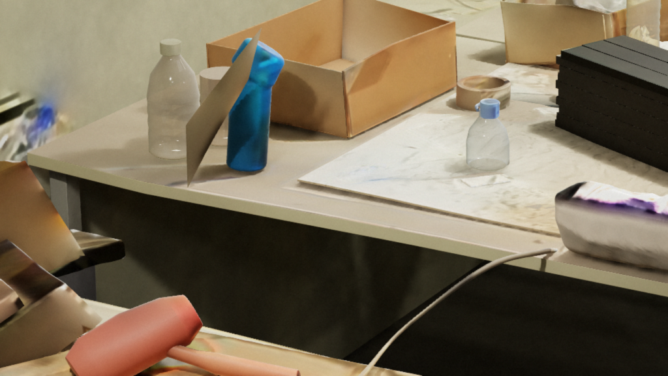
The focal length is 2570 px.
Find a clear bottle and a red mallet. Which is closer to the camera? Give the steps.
Clear bottle: pixel (167, 85), depth ≈ 455.8 cm
Red mallet: pixel (107, 350), depth ≈ 371.6 cm
Depths: 371.6 < 455.8
Closer to the camera: red mallet
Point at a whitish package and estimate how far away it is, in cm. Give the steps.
Location: (639, 237)
Edge pixels: (606, 259), (619, 188)
Apparent size = √((619 - 606)² + (259 - 188)²) = 72 px
Actual size ≈ 11.8 cm
Distance from the camera = focal length · actual size / apparent size = 2570 · 11.8 / 72 = 421.2 cm
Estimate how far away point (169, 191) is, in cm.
449.3
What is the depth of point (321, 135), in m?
4.733
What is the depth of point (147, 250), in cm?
506.4
